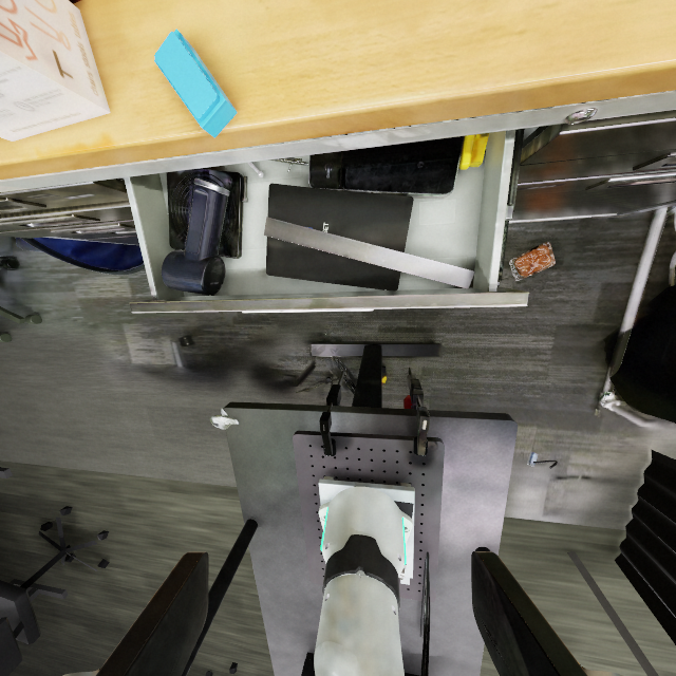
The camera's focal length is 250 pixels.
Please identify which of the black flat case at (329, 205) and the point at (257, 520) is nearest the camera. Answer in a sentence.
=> Of the black flat case at (329, 205) and the point at (257, 520), nearest the camera position is the black flat case at (329, 205).
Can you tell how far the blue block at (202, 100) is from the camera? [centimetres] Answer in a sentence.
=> Looking through the camera, the blue block at (202, 100) is about 21.5 centimetres away.
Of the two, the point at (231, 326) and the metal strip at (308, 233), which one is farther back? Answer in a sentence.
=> Checking the point at (231, 326) against the metal strip at (308, 233), the farther from the camera turns out to be the point at (231, 326).
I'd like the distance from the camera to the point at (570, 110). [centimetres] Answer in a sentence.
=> In this image, the depth of the point at (570, 110) is roughly 23.1 centimetres.
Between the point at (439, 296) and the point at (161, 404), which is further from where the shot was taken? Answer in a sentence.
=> Given the point at (161, 404) and the point at (439, 296), the farther one from the lens is the point at (161, 404).
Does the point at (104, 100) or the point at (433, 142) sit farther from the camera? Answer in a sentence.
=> Of the two, the point at (104, 100) and the point at (433, 142), the farther is the point at (433, 142).
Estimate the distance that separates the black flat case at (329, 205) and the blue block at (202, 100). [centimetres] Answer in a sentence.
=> A string stretched from the black flat case at (329, 205) to the blue block at (202, 100) would measure 17.0 centimetres.
